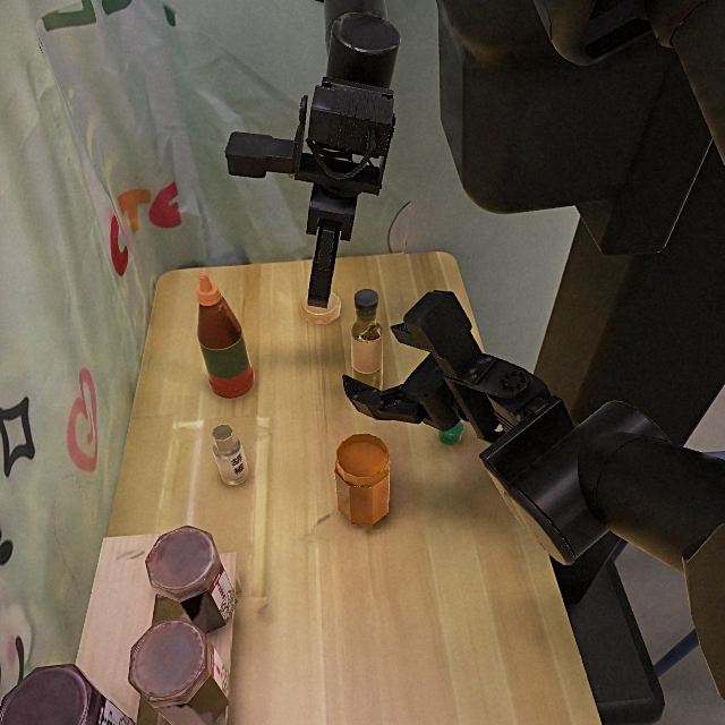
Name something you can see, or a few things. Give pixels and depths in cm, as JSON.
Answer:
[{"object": "orange jar", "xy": [356, 458], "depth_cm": 74.2}, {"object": "oil bottle", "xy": [361, 343], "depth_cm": 83.9}, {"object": "sauce squeeze bottle", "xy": [223, 335], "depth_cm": 83.9}, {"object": "dark jam jar", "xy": [214, 693], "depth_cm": 55.8}]

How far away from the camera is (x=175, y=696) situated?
1.655 feet

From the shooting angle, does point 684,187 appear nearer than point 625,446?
No

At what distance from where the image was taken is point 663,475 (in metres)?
0.384

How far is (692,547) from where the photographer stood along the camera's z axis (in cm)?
30.0

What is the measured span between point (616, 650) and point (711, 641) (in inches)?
40.88

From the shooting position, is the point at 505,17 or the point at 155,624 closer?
the point at 505,17

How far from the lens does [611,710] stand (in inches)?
43.88

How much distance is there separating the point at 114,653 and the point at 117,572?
0.265ft

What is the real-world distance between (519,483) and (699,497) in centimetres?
15.2

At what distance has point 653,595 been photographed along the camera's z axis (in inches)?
57.39

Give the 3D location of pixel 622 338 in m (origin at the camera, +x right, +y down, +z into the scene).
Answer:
(0.276, -0.026, 0.649)

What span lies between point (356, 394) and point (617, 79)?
1.327ft

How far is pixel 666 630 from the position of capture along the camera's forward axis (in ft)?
4.604

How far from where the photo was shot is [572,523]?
45.6 cm

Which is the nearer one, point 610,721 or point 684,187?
point 684,187

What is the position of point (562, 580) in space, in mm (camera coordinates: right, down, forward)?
(372, 406, 1137)

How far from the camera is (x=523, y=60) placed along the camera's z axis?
0.399 meters
